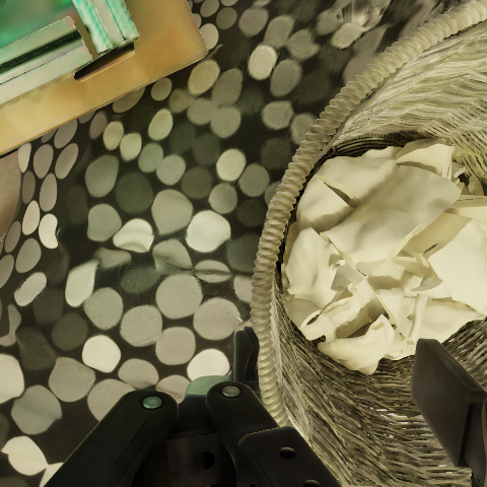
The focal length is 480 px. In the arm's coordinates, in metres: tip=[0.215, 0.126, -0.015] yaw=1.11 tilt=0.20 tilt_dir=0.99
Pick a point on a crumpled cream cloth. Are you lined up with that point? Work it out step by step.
Crumpled cream cloth: pixel (403, 257)
Where the gripper would land: (271, 279)
Offset right in the picture ~ 0.131 m
Offset up in the picture ~ -0.019 m, after correcting for the viewing angle (in raw pixels, the point is above the landing spot)
Picture right, in the arm's axes = (cos(yaw), sin(yaw)) = (cos(1.11), sin(1.11)) = (0.445, 0.896)
Picture up, in the arm's axes = (-sin(yaw), cos(yaw)) = (-0.896, 0.445)
Move = offset right * picture right + offset up * picture up = 0.131 * (0.445, 0.896) + (-0.019) * (-0.896, 0.445) = (0.075, 0.109) m
Goal = tip + move = (0.215, 0.126) + (0.075, 0.109) = (0.290, 0.235) m
Distance to move = sqrt(0.075**2 + 0.109**2) = 0.132 m
Lined up (within 0.02 m)? 0.132 >= 0.02, so no
